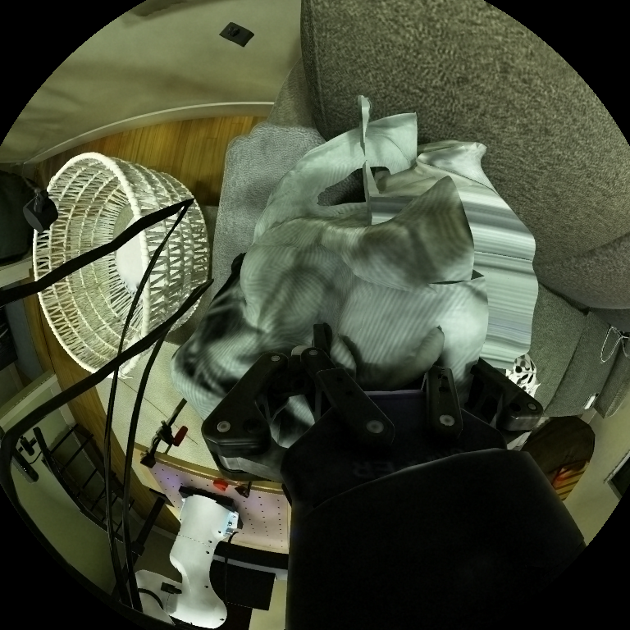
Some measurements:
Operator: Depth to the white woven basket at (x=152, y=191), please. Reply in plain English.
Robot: It's 34.8cm away.
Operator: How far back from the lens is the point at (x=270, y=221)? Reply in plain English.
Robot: 25.1cm from the camera.
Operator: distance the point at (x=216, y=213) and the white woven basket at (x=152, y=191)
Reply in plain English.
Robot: It comes to 26.4cm.
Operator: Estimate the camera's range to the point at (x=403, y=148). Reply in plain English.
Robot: About 19.9cm.
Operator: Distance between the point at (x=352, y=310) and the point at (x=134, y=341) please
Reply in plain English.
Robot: Straight line: 53.5cm.
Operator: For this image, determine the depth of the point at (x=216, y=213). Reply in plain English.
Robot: Looks like 60.5cm.
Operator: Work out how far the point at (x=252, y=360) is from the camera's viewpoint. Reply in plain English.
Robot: The camera is 15.5cm from the point at (x=252, y=360).
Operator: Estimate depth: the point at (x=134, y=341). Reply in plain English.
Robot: Looks like 44.2cm.
